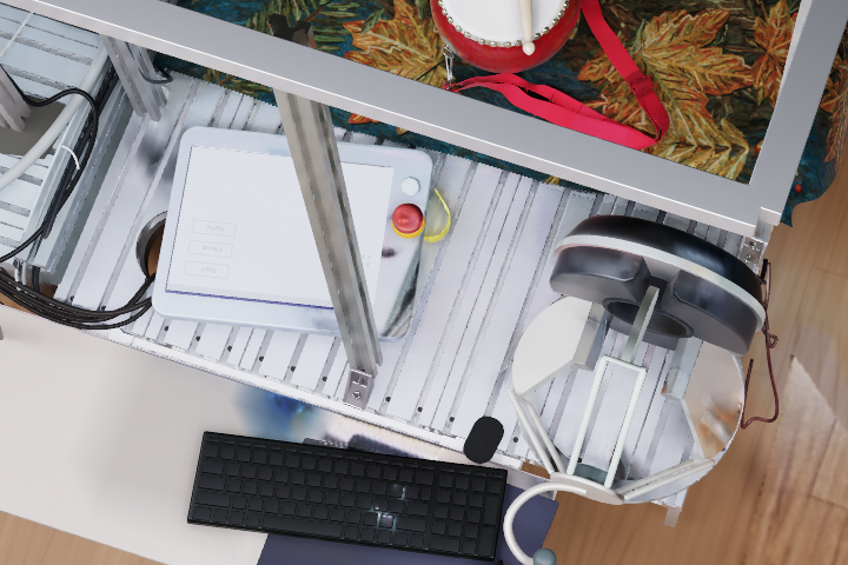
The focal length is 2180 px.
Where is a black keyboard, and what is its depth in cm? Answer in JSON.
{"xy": [342, 503], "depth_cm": 253.4}
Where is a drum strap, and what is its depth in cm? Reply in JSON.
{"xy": [614, 50], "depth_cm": 273.9}
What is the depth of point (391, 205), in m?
2.617
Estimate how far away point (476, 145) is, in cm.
159.6
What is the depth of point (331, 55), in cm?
159.6
